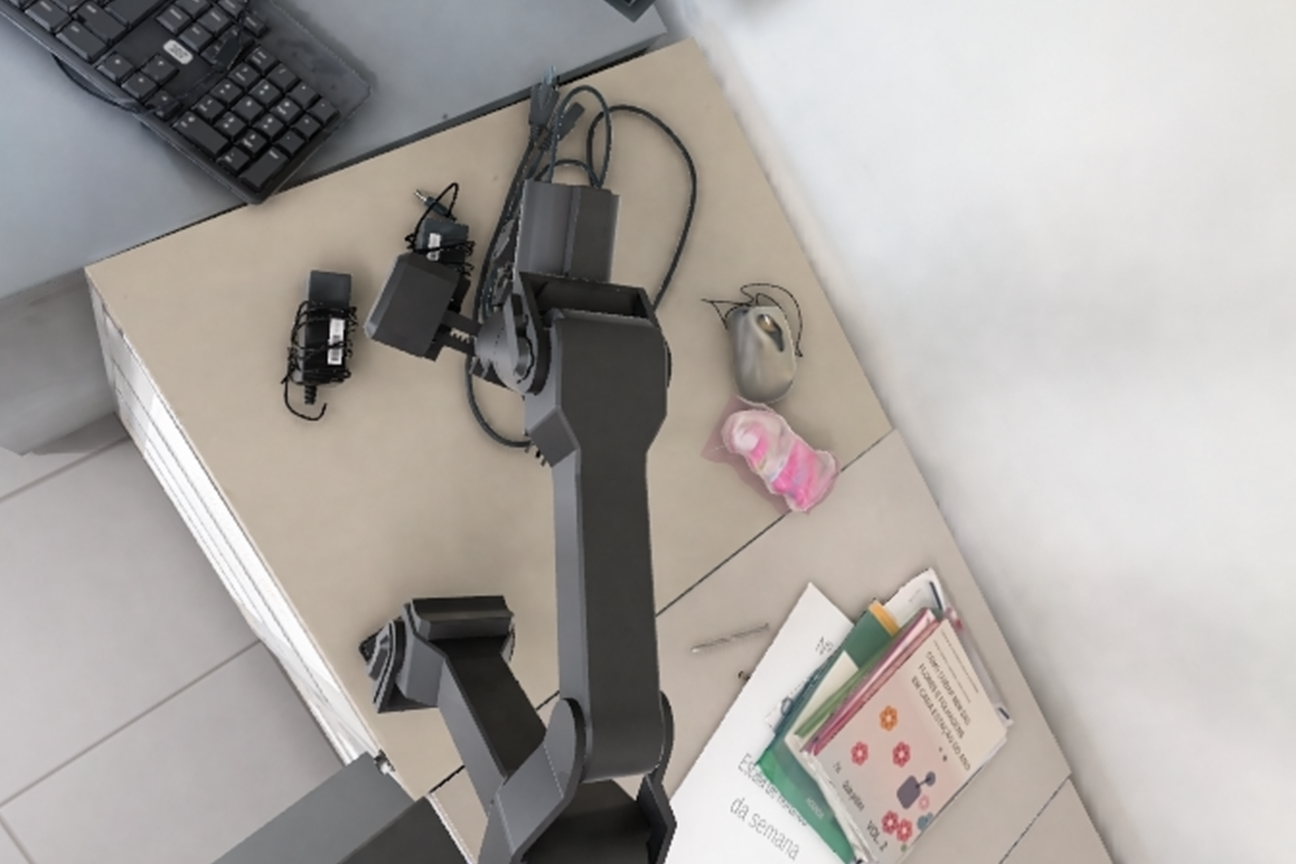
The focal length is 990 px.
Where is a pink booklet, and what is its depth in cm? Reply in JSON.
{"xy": [903, 791], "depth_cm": 100.5}
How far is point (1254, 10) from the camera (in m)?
0.64
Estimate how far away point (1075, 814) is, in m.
1.18
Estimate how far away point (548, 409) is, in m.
0.50
